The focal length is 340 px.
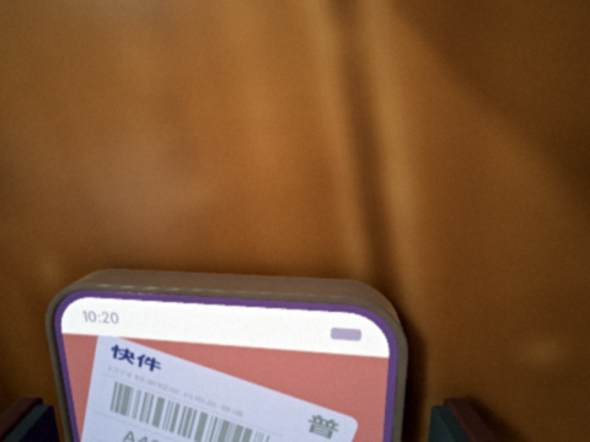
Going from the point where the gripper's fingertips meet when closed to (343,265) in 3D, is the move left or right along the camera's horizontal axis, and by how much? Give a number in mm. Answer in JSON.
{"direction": "right", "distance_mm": 22}

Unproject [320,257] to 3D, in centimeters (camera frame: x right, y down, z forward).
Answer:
(0.5, 0.8, 7.6)

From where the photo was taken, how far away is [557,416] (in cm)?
7.9

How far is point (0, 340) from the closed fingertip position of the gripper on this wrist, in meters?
0.070

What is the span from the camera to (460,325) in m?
0.076

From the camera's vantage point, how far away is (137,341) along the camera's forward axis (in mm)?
73

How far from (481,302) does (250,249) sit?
51mm

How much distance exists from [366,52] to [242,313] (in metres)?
0.057

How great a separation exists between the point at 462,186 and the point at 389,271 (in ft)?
0.075

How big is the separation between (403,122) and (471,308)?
0.042 meters

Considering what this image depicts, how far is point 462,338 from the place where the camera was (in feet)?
0.252

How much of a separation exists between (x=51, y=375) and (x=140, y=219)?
54 millimetres

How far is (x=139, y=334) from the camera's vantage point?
0.239ft

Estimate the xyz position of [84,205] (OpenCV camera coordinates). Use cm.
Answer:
(-5.0, -0.4, 7.9)

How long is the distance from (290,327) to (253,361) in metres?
0.011

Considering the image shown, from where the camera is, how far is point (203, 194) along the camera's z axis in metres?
0.076

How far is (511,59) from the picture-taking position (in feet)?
0.210

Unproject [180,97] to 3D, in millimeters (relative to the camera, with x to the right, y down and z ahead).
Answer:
(-24, -26, 71)

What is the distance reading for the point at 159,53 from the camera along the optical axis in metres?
0.070

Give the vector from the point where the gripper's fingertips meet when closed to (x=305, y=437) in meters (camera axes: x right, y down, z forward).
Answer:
(0.014, 0.003, -0.010)

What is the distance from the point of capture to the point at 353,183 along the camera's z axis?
72mm
